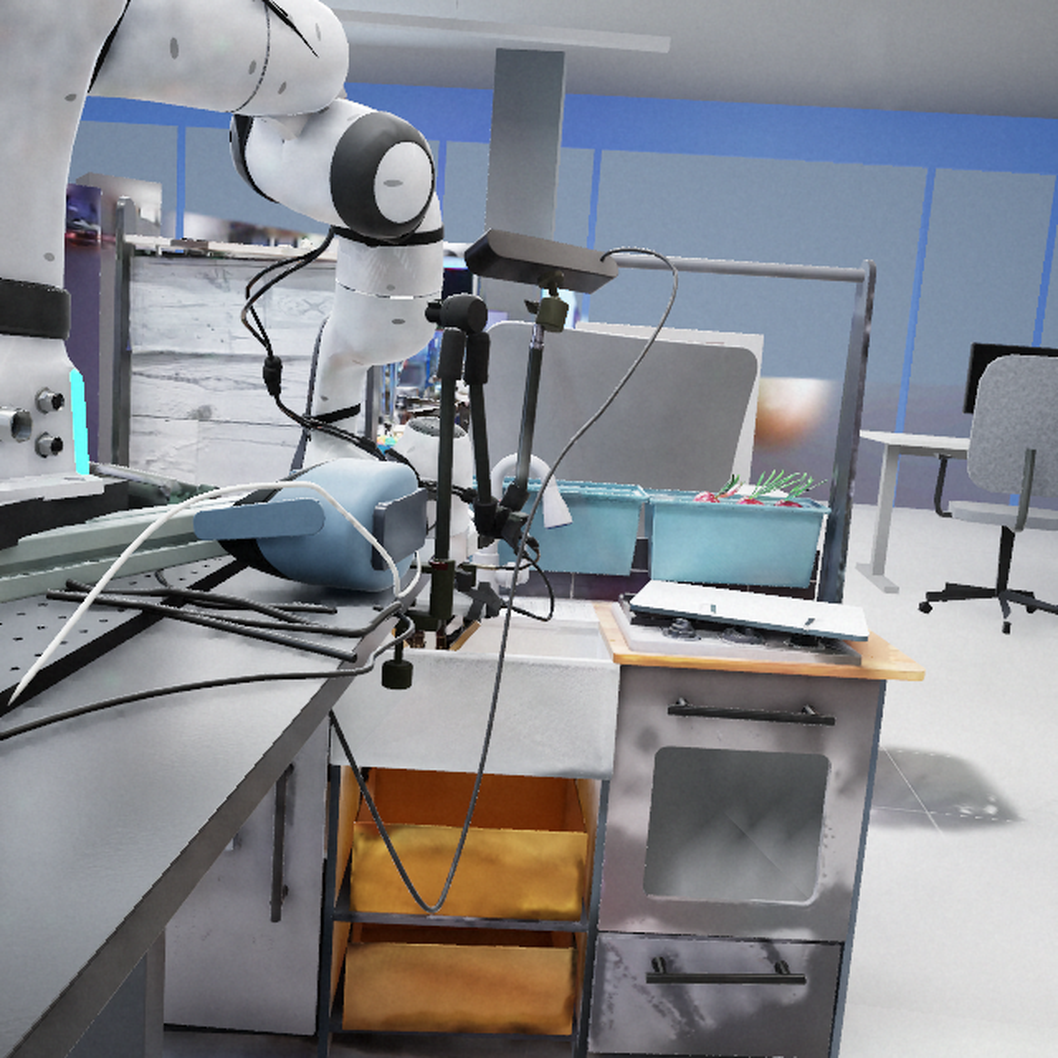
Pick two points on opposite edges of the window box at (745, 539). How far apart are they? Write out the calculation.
True size ≈ 24.9 cm
Endpoints: (645, 534), (817, 544)
Size in pixels = sqrt((817 - 645)^2 + (544 - 534)^2) = 172 px
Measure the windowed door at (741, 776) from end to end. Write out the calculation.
True size ≈ 35.0 cm
Endpoints: (728, 935), (750, 671)
Size in pixels = sqrt((750 - 728)^2 + (935 - 671)^2) = 265 px
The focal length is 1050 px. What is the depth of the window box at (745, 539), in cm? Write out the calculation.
Depth = focal length * true size / size in pixels = 1050 * 24.9 / 172 = 152.0 cm
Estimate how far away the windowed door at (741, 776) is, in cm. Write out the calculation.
Depth = focal length * true size / size in pixels = 1050 * 35.0 / 265 = 138.7 cm
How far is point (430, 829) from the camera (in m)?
1.312
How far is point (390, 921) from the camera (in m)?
1.325
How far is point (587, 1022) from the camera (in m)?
1.359
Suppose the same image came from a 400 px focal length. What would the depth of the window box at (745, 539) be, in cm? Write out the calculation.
Depth = focal length * true size / size in pixels = 400 * 24.9 / 172 = 57.9 cm
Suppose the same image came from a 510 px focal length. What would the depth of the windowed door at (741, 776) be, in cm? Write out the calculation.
Depth = focal length * true size / size in pixels = 510 * 35.0 / 265 = 67.4 cm
